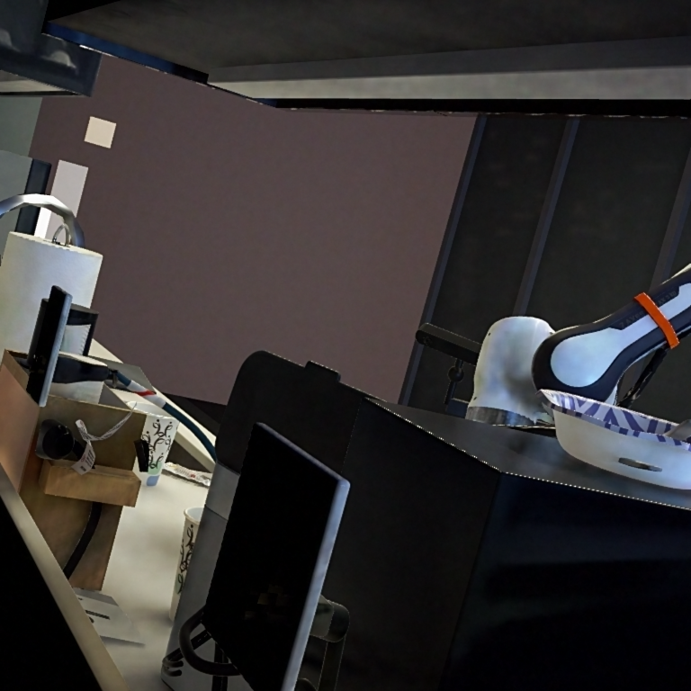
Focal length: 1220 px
The black rectangular panel seen at column 291, row 539 is how far from the camera (centimetres)? Just the number.
60.7
Depth reading at the surface at column 628, row 334 (centimetres)? Just the number.
143.6
Estimate how far from the lens the surface at column 26, row 4 is. (Unit: centimetres) Just the number.
271.1
depth of the surface at column 377, row 508
(Unit: centimetres) Just the number.
81.6
